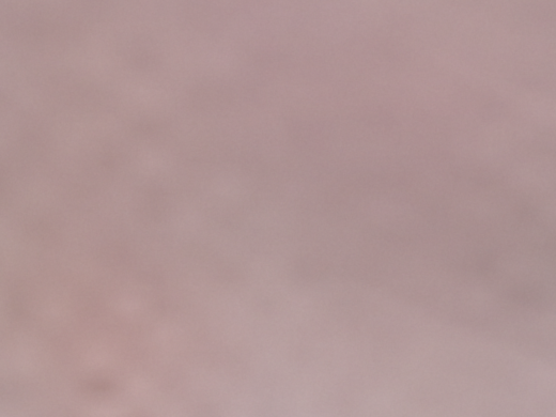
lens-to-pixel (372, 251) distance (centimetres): 6.2
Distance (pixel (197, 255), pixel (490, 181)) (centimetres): 1.4
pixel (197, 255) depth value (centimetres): 6.2
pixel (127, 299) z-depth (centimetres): 6.3
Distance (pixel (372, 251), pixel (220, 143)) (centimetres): 0.9
